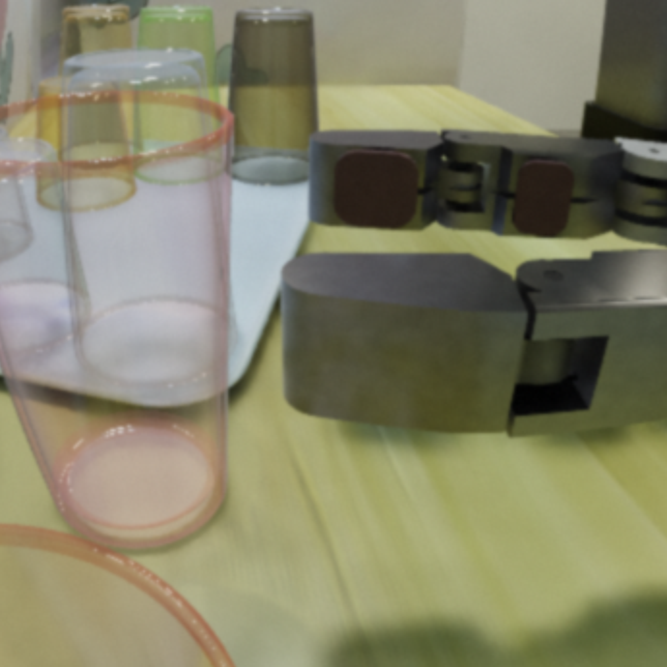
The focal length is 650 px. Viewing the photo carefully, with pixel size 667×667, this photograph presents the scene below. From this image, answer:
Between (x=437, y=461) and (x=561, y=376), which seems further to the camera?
(x=437, y=461)

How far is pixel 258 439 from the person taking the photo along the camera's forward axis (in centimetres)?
26.3

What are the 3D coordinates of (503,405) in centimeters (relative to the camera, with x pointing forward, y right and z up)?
(14.1, 3.7, -1.7)

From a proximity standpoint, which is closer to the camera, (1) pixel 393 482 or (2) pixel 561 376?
(2) pixel 561 376

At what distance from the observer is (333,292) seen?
0.135m

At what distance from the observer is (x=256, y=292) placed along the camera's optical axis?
14.09 inches

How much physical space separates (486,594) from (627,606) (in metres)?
0.047

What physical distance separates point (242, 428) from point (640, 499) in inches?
6.37

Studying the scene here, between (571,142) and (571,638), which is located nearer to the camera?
(571,638)

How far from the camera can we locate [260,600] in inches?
7.74

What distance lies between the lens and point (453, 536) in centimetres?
22.1

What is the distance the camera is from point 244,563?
20.9 cm

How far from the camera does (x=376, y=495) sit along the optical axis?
0.238 meters

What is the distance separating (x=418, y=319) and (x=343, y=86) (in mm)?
864

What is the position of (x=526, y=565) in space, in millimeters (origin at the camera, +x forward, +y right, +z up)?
(208, 64, -82)

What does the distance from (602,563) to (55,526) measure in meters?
0.189

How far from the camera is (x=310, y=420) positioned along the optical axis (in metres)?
0.275
